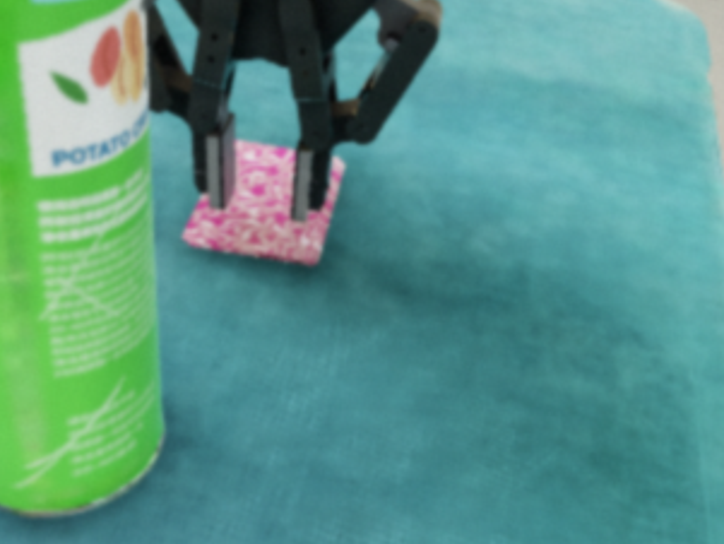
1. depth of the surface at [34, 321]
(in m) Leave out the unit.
0.261
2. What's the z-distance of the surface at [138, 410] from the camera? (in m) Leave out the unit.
0.306
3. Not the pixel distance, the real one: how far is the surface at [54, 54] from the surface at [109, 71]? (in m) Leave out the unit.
0.016
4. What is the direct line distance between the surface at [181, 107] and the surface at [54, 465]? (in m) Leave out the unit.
0.160
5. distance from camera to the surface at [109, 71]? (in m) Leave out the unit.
0.232
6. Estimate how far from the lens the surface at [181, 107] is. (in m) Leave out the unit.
0.394
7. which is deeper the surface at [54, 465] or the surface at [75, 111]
surface at [54, 465]
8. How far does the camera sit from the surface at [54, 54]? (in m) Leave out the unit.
0.219
